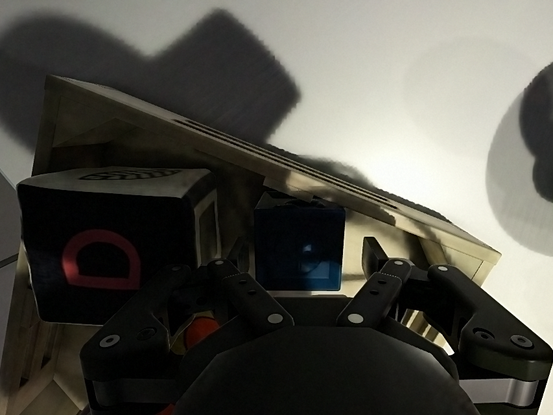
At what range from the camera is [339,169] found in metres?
0.22

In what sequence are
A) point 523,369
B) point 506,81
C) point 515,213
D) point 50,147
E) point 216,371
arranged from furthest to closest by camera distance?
1. point 515,213
2. point 506,81
3. point 50,147
4. point 523,369
5. point 216,371

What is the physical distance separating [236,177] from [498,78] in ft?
0.66

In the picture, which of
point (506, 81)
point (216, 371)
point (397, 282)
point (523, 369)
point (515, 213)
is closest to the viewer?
point (216, 371)

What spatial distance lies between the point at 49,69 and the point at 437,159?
285mm

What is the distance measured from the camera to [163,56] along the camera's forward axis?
0.21 metres

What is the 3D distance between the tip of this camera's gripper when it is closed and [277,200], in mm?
38

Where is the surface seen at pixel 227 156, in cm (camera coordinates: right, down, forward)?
(-2.7, -2.9, 17.0)

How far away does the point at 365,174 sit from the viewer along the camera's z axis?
0.722ft

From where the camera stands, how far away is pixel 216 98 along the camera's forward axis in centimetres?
21.3

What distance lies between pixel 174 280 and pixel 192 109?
0.14m

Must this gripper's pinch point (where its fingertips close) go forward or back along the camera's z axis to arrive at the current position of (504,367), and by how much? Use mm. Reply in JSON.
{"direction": "back", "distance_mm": 112}

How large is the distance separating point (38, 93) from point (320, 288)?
0.24 metres

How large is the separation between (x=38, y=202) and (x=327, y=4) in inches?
7.98

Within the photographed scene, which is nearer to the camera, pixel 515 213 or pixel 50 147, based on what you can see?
pixel 50 147

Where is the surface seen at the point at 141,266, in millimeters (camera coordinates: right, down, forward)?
(-69, 30, 156)

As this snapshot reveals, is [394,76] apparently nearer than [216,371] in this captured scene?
No

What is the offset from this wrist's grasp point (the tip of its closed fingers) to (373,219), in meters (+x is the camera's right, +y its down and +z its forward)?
(0.056, -0.017, 0.029)

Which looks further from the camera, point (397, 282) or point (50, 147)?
point (50, 147)

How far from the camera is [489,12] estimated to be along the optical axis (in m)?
0.19

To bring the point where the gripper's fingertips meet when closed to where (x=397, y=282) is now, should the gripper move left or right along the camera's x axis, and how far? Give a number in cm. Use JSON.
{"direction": "right", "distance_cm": 2.8}

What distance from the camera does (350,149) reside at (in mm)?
216

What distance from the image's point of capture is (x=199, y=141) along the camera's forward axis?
0.552 feet

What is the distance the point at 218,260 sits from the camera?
14.5 centimetres

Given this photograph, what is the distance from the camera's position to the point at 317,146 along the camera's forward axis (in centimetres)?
21.7

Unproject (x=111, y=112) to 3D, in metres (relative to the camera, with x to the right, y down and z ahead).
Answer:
(-0.090, -0.052, 0.168)

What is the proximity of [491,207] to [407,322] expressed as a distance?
11.5 cm
